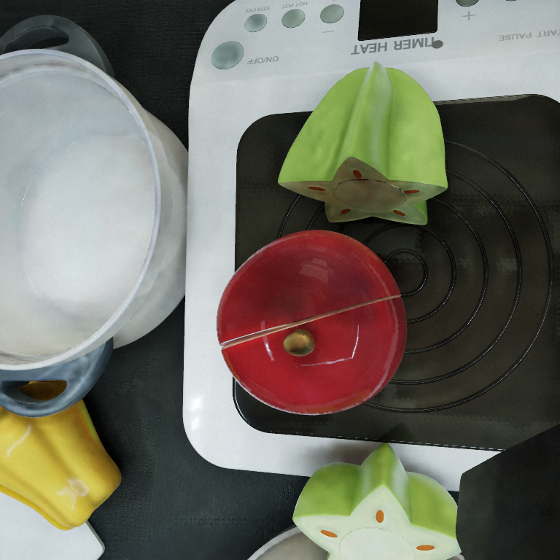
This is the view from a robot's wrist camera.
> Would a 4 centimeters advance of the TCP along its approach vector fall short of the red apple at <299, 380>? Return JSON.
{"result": true}
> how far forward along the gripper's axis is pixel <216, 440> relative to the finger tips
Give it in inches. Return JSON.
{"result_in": 4.5}
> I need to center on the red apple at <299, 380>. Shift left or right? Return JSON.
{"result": "right"}
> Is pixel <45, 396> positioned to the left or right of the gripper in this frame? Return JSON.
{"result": "left"}
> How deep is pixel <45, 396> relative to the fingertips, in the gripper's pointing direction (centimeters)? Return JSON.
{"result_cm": 13.6}
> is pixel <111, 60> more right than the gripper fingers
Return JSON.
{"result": false}
